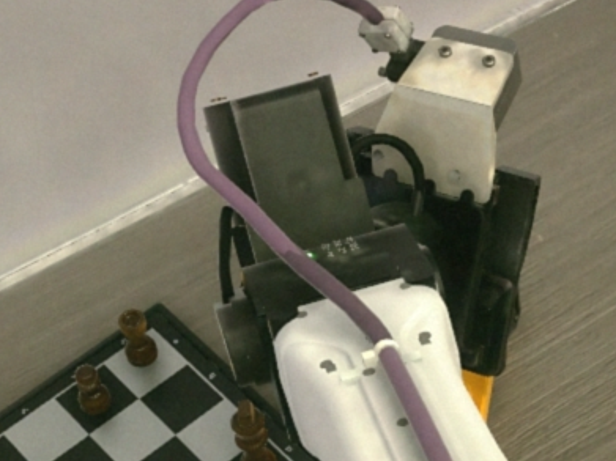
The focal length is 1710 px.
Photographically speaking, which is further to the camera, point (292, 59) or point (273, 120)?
point (292, 59)

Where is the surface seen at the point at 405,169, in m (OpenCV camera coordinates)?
(0.046, -0.029, 0.798)

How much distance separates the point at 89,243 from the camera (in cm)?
102.3

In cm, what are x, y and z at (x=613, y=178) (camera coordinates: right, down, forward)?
(17.3, -3.0, 96.5)

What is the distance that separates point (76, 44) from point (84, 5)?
0.081ft

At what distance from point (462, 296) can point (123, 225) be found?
0.30 metres

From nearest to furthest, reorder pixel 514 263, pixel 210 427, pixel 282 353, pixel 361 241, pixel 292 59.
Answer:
1. pixel 282 353
2. pixel 361 241
3. pixel 514 263
4. pixel 210 427
5. pixel 292 59

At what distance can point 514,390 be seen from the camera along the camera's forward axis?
0.88 m

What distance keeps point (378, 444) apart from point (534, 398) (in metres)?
0.36

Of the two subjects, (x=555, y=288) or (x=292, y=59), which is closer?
(x=555, y=288)

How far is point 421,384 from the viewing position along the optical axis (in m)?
0.55

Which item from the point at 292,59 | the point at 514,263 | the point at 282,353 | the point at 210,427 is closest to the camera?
the point at 282,353

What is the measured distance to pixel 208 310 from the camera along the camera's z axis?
93.7 cm

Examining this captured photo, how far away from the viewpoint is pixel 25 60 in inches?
36.04

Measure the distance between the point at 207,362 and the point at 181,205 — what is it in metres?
0.13

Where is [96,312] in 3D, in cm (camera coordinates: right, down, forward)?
(-11.6, 4.5, 94.5)

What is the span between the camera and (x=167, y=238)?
97.4cm

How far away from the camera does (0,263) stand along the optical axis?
1000 millimetres

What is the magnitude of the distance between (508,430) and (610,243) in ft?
0.45

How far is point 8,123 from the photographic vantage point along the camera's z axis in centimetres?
93.7

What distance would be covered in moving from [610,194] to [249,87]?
223 millimetres

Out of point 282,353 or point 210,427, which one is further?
point 210,427

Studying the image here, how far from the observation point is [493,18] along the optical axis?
110.1 cm
